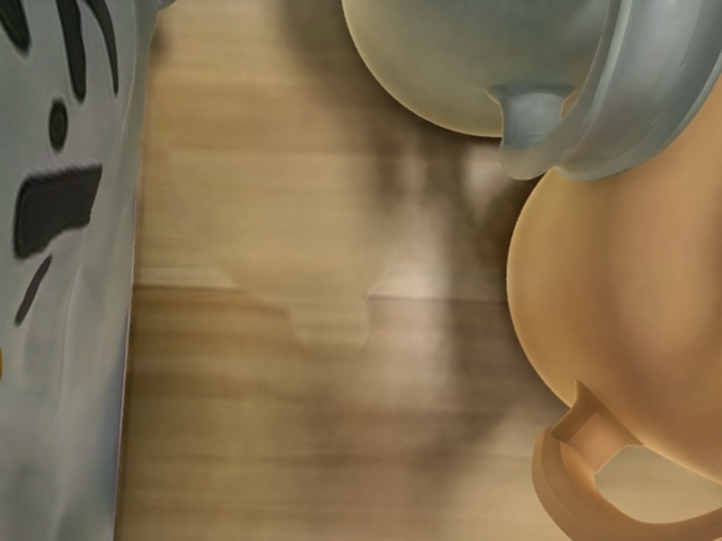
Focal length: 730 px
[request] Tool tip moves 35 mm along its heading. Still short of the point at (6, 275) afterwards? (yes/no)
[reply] Yes
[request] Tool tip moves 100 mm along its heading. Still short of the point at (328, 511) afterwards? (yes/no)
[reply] Yes
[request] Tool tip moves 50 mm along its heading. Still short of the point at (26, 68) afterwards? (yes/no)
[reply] Yes
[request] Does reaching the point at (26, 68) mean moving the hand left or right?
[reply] Left
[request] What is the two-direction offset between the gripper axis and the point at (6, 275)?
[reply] Left: 81 mm; down: 29 mm
